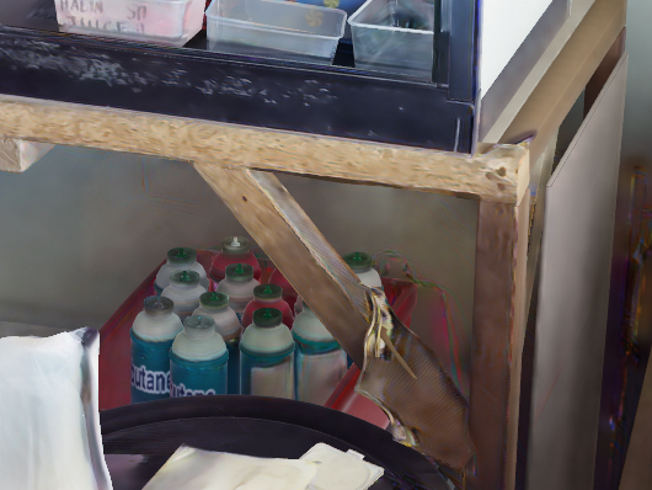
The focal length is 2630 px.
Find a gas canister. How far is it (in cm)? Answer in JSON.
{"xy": [265, 341], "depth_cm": 296.3}
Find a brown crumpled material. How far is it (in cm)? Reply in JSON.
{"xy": [436, 401], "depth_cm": 263.9}
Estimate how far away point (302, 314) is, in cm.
301.1
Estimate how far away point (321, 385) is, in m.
3.019
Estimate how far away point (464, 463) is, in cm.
263.5
